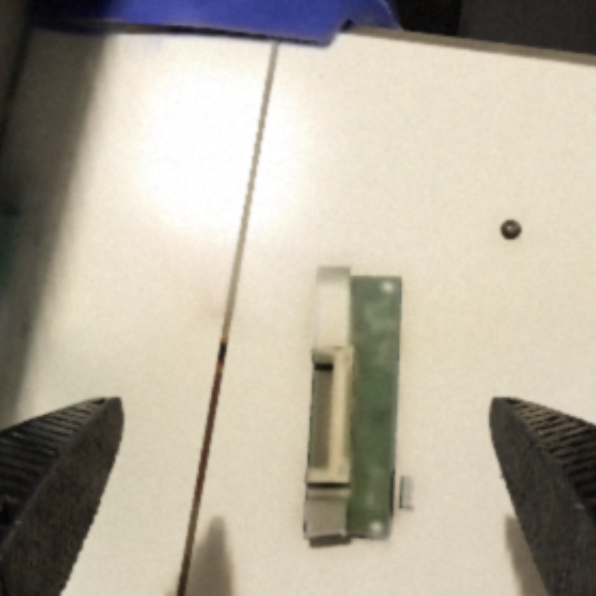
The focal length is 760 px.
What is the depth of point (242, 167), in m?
0.287
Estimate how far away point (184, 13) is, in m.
0.295
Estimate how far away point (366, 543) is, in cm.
26.5
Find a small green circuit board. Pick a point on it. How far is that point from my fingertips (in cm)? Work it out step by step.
Where the fingertips would meet: pixel (307, 376), depth: about 21.2 cm
Small green circuit board: pixel (368, 387), depth: about 27.0 cm
Ahead = object depth - fingertip depth = 27.0 - 21.2 = 5.8 cm
Right of the fingertips: about 2.1 cm
Down from the fingertips: about 0.9 cm
Total distance = sqrt(ahead^2 + right^2 + down^2) = sqrt(5.8^2 + 2.1^2 + 0.9^2) = 6.2 cm
